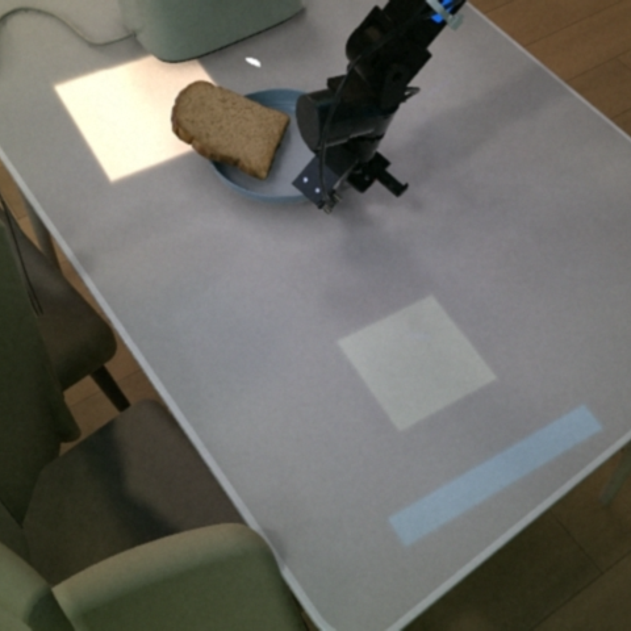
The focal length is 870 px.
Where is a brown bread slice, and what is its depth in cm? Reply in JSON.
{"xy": [254, 136], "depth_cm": 120.5}
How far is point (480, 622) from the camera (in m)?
1.627
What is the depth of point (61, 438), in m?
1.335
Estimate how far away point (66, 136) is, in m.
1.241
